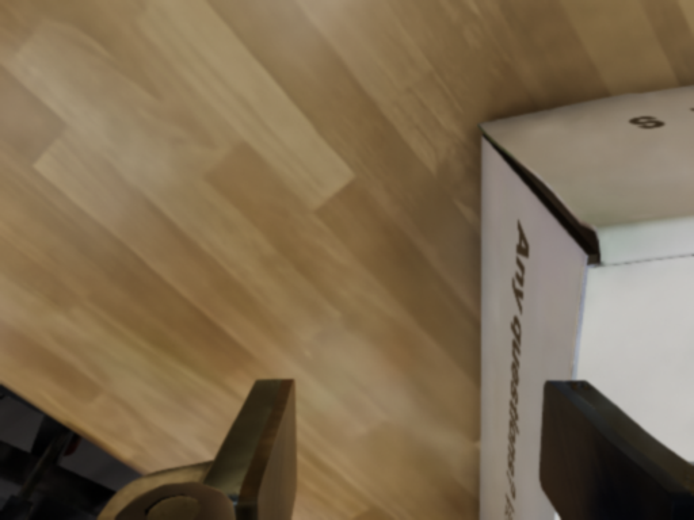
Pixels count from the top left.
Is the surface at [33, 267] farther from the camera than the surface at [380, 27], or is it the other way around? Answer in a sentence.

Of the pair the surface at [33, 267] and the surface at [380, 27], the one farther out is the surface at [33, 267].

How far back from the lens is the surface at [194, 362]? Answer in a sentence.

Along the camera's viewing axis, the surface at [194, 362] is 0.287 m out.

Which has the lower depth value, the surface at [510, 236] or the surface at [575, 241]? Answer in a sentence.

Looking at the surface at [510, 236] and the surface at [575, 241], the camera sits closer to the surface at [575, 241].

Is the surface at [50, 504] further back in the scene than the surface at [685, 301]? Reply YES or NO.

YES.

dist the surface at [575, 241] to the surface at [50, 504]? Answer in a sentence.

The surface at [575, 241] and the surface at [50, 504] sit about 0.369 m from each other.

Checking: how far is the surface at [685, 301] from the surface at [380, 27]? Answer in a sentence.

The distance separating the surface at [685, 301] and the surface at [380, 27] is roughly 0.146 m.

